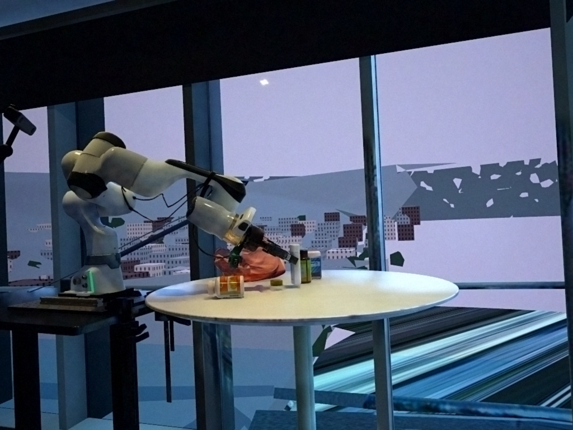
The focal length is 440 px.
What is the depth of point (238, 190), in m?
1.33
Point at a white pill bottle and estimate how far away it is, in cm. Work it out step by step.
Location: (225, 286)
Endpoints: (212, 287), (243, 285)
Apparent span = sqrt((243 - 212)^2 + (287 - 285)^2) = 31 px
Real span: about 8.4 cm
Depth = focal length * real span / apparent span = 440 * 8.4 / 31 = 119.2 cm
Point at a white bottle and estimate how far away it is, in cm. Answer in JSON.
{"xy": [294, 275], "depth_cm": 131.1}
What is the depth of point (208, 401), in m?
2.48
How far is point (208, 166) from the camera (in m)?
2.62
